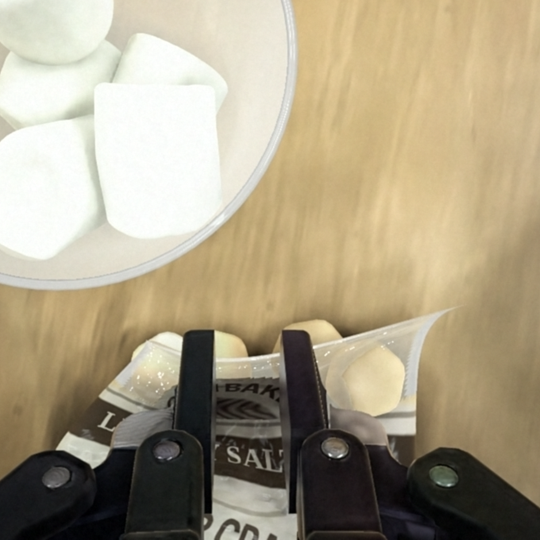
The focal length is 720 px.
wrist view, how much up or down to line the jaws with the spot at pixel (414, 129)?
Around 0.040 metres up, I think.

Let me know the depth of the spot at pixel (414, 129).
Roughly 0.204 metres.

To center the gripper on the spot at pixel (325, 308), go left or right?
The spot at pixel (325, 308)? right.

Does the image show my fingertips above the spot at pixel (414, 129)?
No.

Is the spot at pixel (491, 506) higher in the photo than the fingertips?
No.

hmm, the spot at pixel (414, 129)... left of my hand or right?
That's right.

